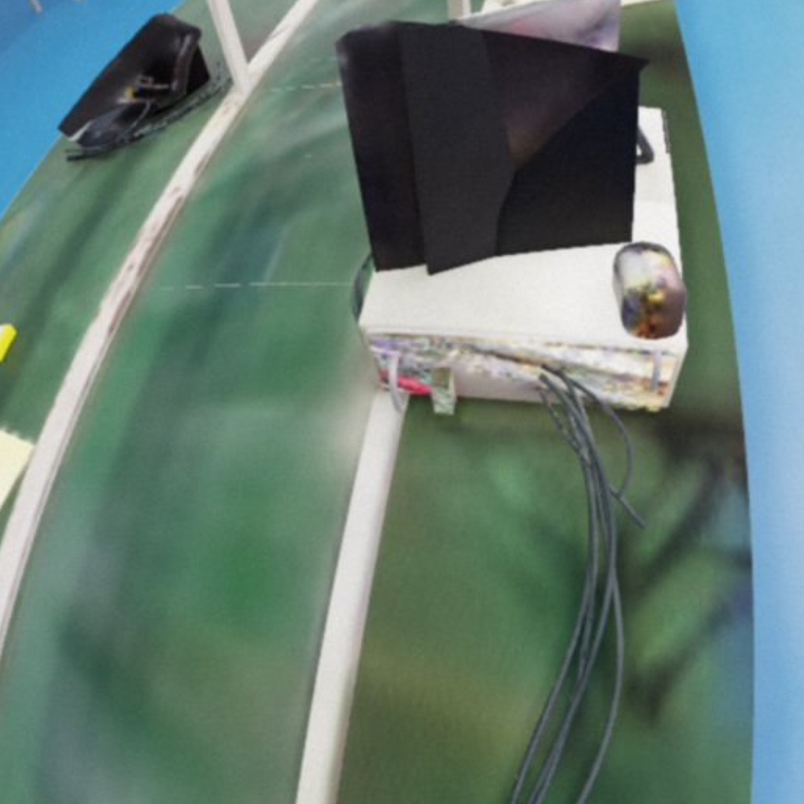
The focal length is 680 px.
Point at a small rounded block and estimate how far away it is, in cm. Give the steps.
Position in the image: (634, 274)
Opposite edges: (614, 299), (683, 282)
Size in the image = sqrt((683 - 614)**2 + (299 - 282)**2) = 71 px
Real size ~ 6.7 cm
Depth = focal length * real size / size in the image = 680 * 6.7 / 71 = 64.2 cm
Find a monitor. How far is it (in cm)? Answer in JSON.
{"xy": [512, 160], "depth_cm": 59.5}
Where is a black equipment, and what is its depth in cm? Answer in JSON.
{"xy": [96, 119], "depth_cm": 99.7}
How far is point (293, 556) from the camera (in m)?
0.671
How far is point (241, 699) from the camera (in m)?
0.605
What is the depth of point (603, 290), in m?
0.648
